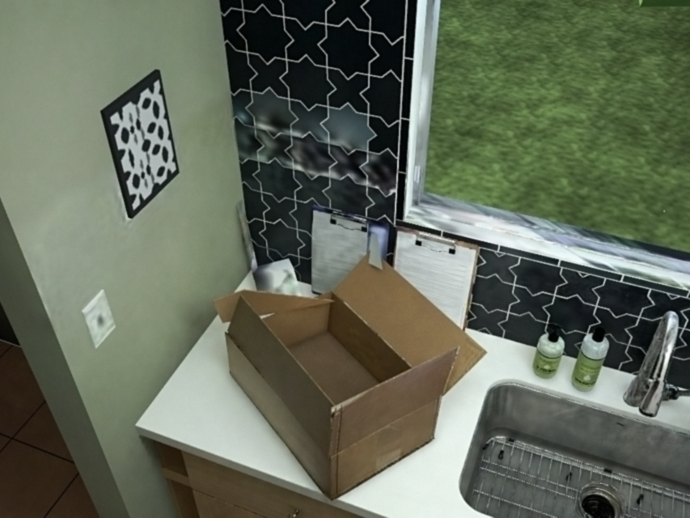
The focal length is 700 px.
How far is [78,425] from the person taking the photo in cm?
165.4

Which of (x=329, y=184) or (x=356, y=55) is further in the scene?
(x=329, y=184)

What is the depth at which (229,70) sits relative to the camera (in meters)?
1.798

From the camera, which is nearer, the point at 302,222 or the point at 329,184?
the point at 329,184

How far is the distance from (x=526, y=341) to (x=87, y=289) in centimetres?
118.2

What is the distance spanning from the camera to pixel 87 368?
61.09 inches

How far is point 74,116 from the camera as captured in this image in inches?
51.82

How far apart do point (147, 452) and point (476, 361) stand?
91.9 cm

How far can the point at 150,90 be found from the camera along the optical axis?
1.496m

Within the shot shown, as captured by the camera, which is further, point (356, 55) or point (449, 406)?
point (449, 406)

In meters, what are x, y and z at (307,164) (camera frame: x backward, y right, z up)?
(-1.893, -0.100, 0.253)

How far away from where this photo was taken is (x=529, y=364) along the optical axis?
1946 millimetres

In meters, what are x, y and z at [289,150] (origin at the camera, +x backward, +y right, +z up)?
(-1.888, -0.149, 0.289)

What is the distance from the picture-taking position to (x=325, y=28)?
1.619 meters

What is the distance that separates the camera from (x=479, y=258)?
6.135 feet

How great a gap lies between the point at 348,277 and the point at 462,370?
43.0 cm

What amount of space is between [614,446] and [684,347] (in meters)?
0.337
